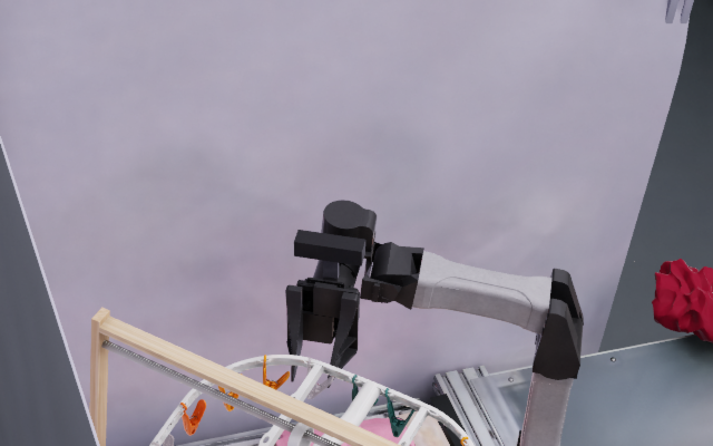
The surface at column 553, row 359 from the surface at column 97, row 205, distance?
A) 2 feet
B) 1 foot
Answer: A
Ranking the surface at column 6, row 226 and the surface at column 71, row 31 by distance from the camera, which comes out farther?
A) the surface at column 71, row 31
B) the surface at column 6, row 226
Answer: A
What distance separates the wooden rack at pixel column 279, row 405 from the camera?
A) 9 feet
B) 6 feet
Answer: B
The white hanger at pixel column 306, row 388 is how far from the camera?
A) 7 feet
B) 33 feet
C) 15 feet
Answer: A
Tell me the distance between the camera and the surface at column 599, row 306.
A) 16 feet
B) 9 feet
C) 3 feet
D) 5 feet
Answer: B
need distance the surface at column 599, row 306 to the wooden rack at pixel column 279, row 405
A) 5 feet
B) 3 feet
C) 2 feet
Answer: B
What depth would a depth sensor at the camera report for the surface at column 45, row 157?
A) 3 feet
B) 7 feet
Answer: B
